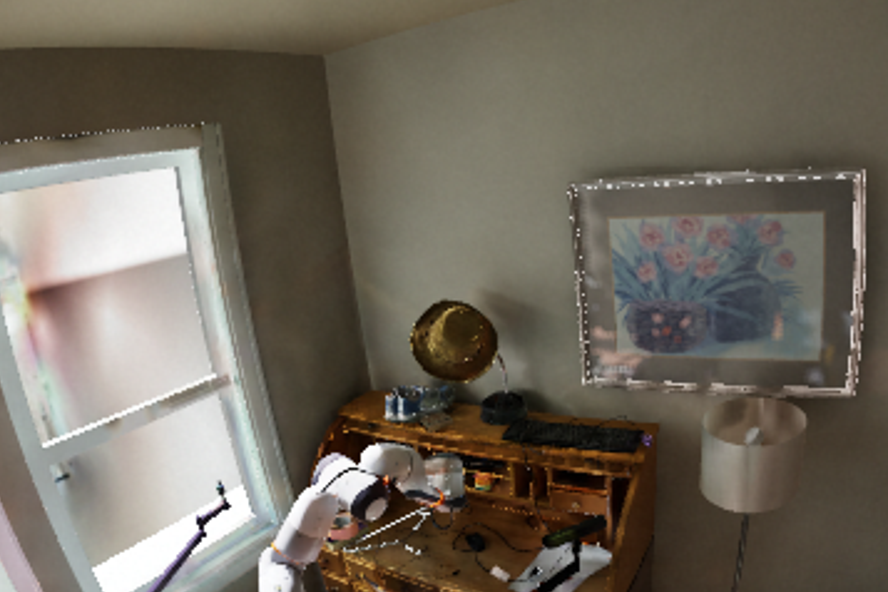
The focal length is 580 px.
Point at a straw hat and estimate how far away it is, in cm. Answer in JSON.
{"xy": [471, 344], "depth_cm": 186.4}
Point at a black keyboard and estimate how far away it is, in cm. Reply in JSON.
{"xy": [618, 439], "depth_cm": 171.0}
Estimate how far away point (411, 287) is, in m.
2.303
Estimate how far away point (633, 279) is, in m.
1.785
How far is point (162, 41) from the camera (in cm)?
160.5
